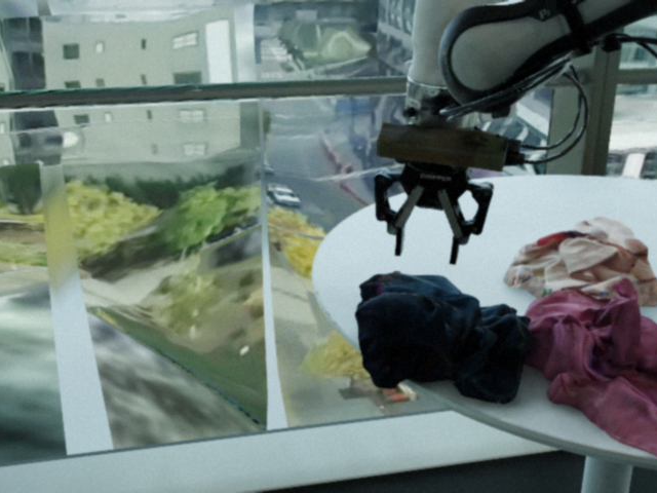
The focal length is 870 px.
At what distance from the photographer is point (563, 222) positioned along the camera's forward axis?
5.035ft

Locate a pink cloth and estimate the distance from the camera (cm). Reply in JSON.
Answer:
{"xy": [626, 365], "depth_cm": 102.2}

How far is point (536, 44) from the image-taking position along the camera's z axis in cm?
79.4

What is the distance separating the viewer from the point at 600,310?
1088 mm

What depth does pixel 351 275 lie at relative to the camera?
1312 mm

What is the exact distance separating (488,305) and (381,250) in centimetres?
24.7

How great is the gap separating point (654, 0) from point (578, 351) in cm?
42.0

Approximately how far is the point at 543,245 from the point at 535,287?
0.283 ft

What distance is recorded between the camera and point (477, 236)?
146.7cm

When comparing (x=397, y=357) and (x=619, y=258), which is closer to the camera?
(x=397, y=357)

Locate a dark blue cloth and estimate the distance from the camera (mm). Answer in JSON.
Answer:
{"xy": [436, 313], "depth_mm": 994}

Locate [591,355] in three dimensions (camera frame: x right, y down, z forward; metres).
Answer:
(0.312, 0.130, 1.028)

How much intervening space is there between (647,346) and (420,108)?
1.383 feet

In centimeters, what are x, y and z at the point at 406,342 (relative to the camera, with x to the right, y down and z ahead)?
(9.0, 11.1, 100.1)

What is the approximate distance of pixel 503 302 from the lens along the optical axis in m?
1.23

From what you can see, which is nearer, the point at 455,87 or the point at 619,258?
the point at 455,87

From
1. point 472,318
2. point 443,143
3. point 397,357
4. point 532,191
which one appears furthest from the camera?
point 532,191

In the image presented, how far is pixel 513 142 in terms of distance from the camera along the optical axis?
92.0cm

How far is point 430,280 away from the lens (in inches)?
46.62
